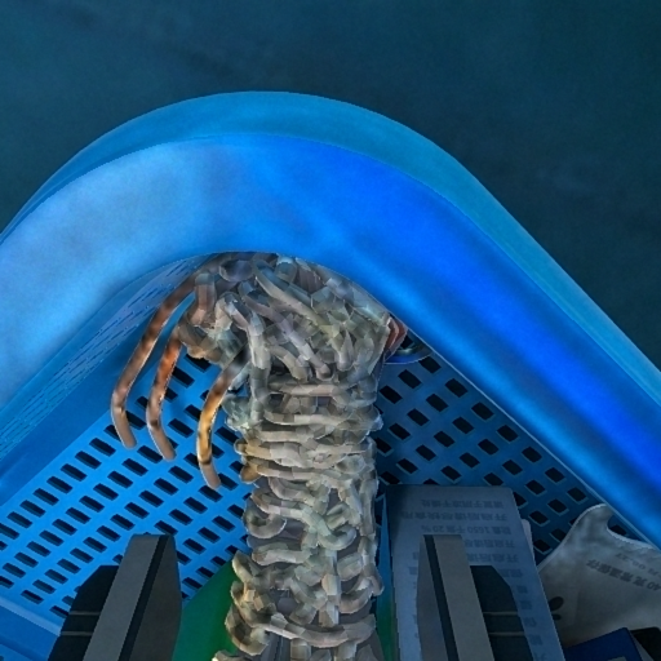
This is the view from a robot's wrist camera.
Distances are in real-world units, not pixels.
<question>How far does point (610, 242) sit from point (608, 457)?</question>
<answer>4.3in</answer>
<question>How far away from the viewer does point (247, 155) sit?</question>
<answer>2.8in</answer>
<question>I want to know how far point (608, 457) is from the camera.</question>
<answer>3.6in</answer>
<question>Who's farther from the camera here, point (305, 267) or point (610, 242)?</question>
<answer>point (610, 242)</answer>
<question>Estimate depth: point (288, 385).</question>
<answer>6.7in</answer>
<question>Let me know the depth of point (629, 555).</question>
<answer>8.8in</answer>
